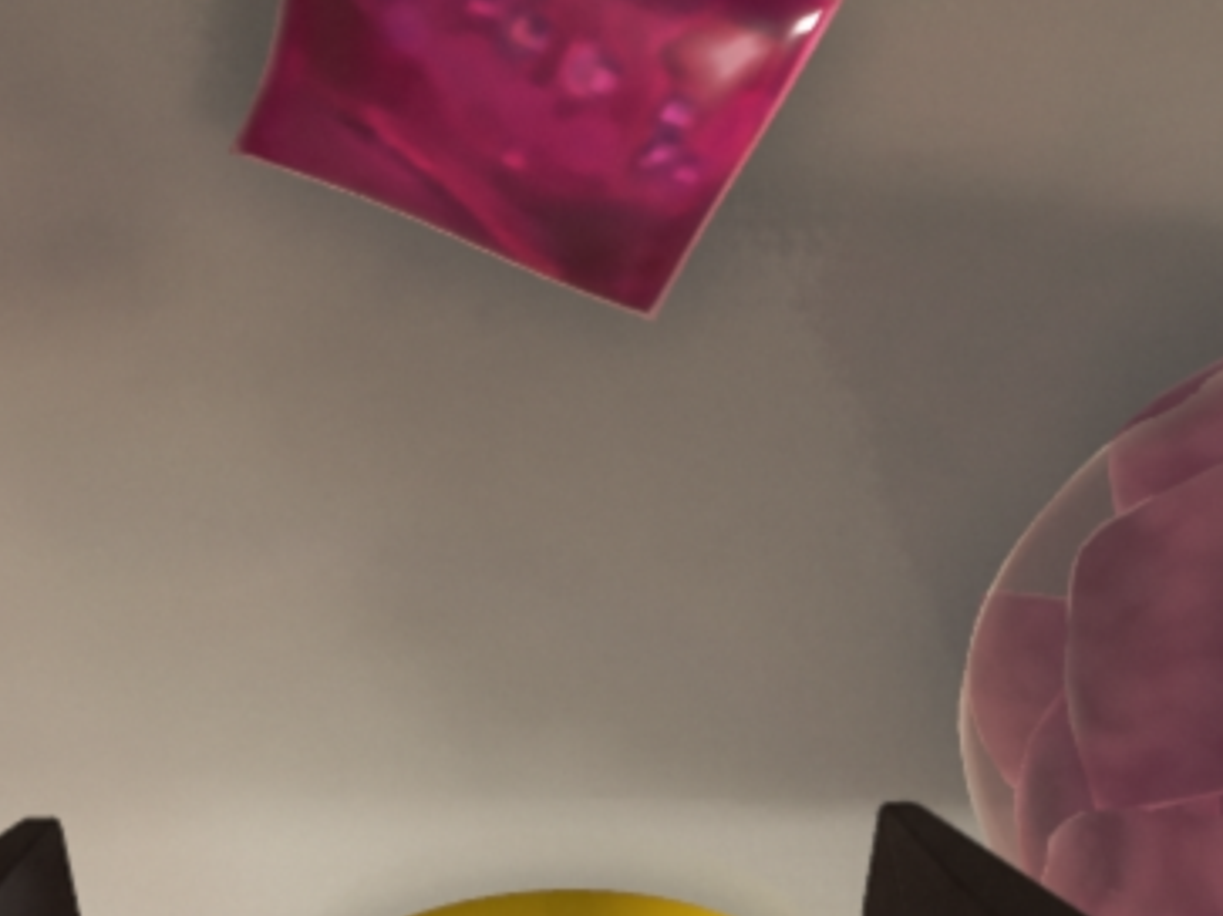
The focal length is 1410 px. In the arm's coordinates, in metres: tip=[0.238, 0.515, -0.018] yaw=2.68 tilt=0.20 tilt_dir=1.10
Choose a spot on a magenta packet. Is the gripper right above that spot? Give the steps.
Magenta packet: pixel (537, 45)
Going straight down, the gripper lands at: (462, 338)
Error right in the image ≈ 0.009 m
Error up in the image ≈ 0.042 m
Image right, in the arm's axes = (cos(yaw), sin(yaw)) = (cos(2.68), sin(2.68)) = (-0.895, 0.445)
Image up, in the arm's axes = (-sin(yaw), cos(yaw)) = (-0.445, -0.895)
Move = error right × image right + error up × image up = 0.009 × (-0.895, 0.445) + 0.042 × (-0.445, -0.895) = (-0.027, -0.034) m
New position = tip + move = (0.238, 0.515) + (-0.027, -0.034) = (0.211, 0.481) m
Length of the move = √((-0.027)² + (-0.034)²) = 0.043 m
Lined up (within 0.02 m)? 0.043 ≥ 0.02, so no
